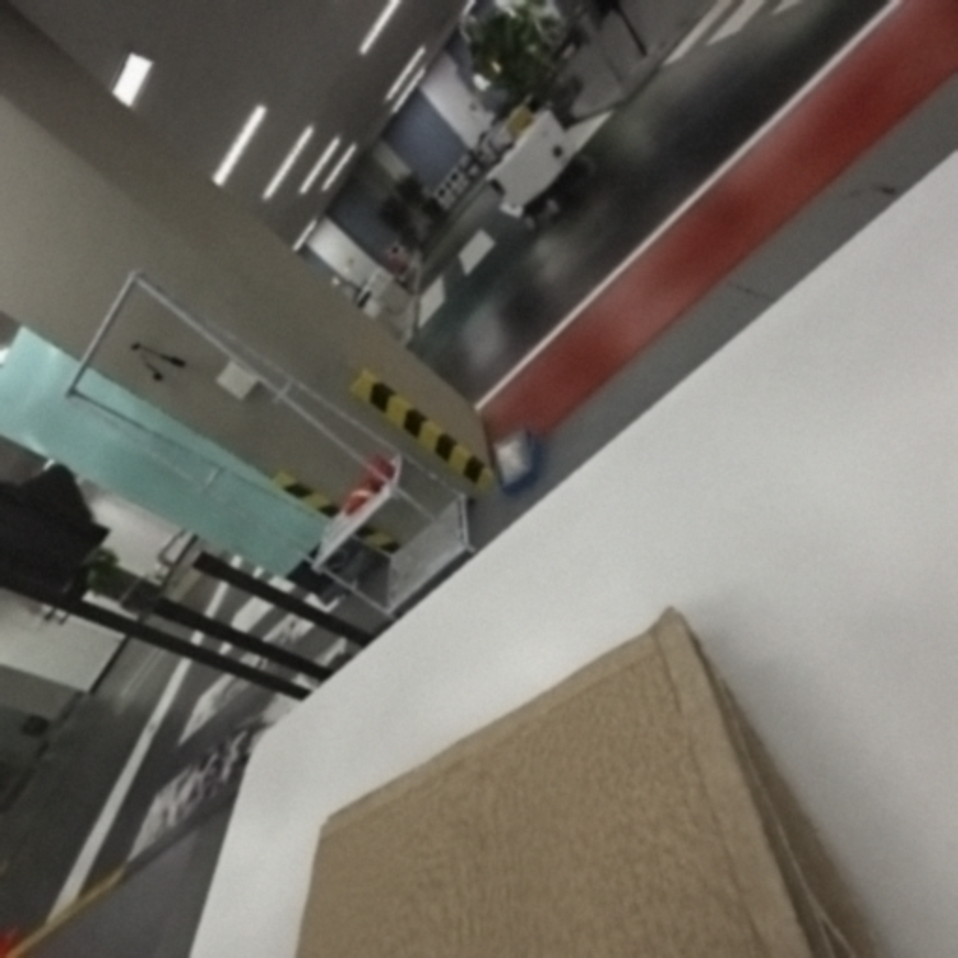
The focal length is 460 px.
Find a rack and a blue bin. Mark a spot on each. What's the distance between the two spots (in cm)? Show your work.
Rack: at (449, 547), depth ≈ 206.2 cm
Blue bin: at (528, 474), depth ≈ 195.5 cm
Offset across the image ≈ 46.8 cm
Depth offset = 206.2 − 195.5 = 10.7 cm
Total distance = √(offset across the image² + depth offset²) = √(46.8² + 10.7²) = 48.0 cm
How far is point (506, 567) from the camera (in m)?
0.464
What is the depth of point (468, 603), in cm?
47.6
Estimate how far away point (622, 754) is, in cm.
22.9
